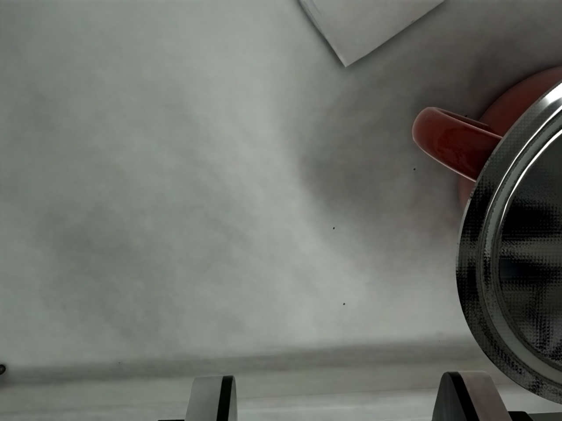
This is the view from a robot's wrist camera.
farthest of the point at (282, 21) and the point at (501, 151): the point at (282, 21)
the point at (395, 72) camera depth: 193 millimetres
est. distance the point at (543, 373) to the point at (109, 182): 163 millimetres
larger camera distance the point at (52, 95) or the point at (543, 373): the point at (52, 95)
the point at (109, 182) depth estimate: 211 millimetres
